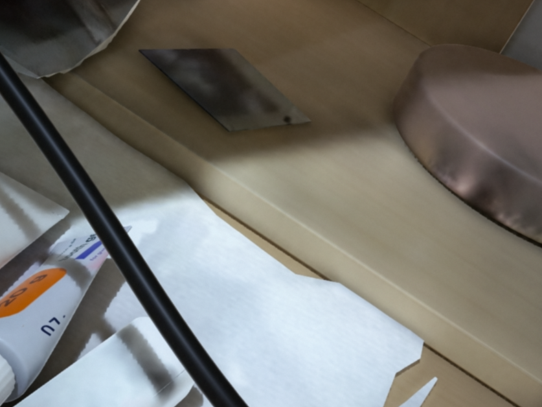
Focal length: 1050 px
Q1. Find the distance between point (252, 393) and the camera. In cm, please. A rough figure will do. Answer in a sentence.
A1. That's 31 cm.

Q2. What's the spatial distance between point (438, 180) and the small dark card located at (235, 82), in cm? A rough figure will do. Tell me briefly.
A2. approx 9 cm

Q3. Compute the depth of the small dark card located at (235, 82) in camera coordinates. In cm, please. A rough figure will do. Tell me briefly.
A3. 43 cm or so.

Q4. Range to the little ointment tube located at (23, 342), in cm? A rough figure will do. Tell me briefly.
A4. Approximately 26 cm.

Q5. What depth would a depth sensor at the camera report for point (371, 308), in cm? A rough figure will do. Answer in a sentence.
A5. Point (371, 308) sits about 36 cm away.

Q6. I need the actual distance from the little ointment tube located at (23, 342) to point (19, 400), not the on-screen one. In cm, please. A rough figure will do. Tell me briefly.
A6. About 2 cm apart.

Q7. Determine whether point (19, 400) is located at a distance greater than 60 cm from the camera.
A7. Nope.

